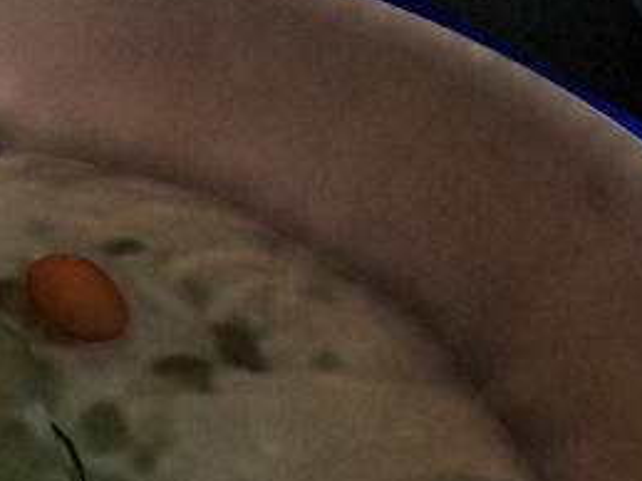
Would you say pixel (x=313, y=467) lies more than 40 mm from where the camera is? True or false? True.
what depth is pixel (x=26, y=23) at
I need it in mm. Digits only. 120
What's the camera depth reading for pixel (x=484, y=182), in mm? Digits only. 104
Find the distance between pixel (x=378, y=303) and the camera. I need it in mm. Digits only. 108
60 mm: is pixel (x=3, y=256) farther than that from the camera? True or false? True.
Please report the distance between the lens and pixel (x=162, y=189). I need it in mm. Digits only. 120
